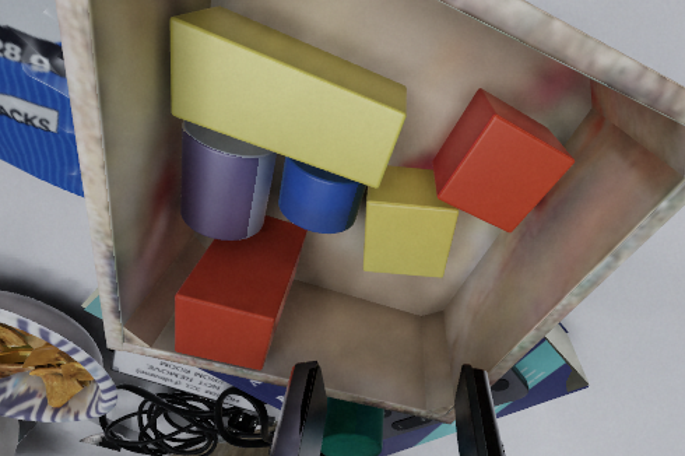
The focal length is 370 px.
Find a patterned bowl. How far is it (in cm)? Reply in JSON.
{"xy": [98, 397], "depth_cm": 28.4}
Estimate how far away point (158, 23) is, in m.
0.085
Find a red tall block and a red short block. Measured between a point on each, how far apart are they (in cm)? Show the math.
Red tall block: at (208, 302), depth ≈ 11.0 cm
Red short block: at (474, 165), depth ≈ 10.7 cm
Offset in the image plane ≈ 8.8 cm
Depth offset = 11.0 - 10.7 = 0.3 cm
Total distance = sqrt(offset in the image plane^2 + depth offset^2) = sqrt(8.8^2 + 0.3^2) = 8.8 cm
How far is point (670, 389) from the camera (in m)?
0.317
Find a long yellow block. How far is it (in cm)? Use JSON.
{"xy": [292, 104], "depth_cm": 9.6}
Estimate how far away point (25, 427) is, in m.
0.388
